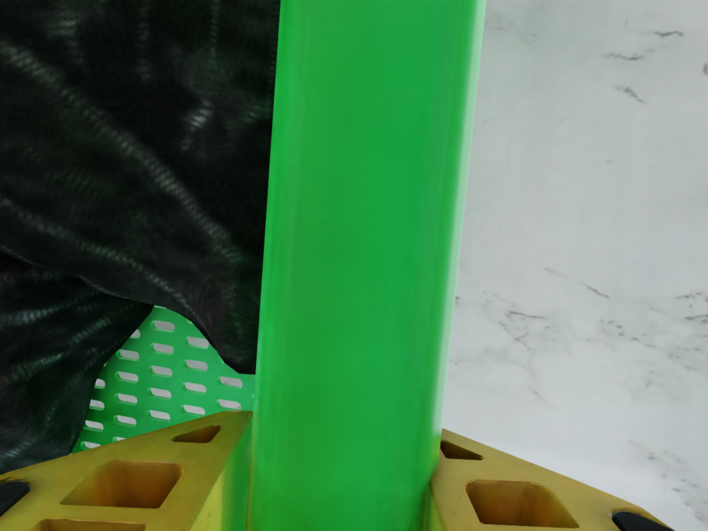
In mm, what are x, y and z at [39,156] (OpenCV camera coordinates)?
(-60, -21, 109)

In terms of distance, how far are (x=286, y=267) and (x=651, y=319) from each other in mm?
184

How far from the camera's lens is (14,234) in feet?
0.364

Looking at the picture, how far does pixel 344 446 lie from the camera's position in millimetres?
68

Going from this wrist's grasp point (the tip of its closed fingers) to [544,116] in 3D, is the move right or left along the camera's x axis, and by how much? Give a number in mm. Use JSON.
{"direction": "right", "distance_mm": 72}

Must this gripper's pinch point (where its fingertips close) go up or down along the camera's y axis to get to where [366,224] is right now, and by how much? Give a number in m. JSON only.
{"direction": "up", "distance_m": 0.034}

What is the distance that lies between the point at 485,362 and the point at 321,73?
17.8cm

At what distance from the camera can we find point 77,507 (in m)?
0.061

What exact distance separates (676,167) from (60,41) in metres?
0.191

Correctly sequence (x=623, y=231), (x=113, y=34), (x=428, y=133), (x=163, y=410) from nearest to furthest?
(x=428, y=133) → (x=113, y=34) → (x=163, y=410) → (x=623, y=231)

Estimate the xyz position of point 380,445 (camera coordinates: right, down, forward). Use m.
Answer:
(0.003, 0.021, 0.067)

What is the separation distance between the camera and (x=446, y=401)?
229 mm

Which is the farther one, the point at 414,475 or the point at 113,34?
the point at 113,34

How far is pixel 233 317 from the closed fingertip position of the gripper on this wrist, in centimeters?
4.1

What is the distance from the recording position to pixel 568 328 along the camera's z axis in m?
0.215

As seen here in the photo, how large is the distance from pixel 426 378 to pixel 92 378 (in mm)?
147

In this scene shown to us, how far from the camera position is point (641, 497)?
0.220 m

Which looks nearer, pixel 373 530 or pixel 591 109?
pixel 373 530

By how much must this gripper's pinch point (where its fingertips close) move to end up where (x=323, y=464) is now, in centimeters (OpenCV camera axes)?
(0.0, -0.5, -2.7)

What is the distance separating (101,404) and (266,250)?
226mm

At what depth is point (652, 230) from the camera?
0.204 metres

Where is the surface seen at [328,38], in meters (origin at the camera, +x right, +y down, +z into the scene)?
(-0.003, -0.026, 0.065)

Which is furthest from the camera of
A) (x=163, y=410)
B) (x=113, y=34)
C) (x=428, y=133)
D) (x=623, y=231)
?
(x=623, y=231)

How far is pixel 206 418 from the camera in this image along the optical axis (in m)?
0.085

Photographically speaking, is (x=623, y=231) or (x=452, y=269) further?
(x=623, y=231)

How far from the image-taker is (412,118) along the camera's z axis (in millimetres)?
63

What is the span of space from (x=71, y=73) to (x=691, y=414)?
8.88 inches
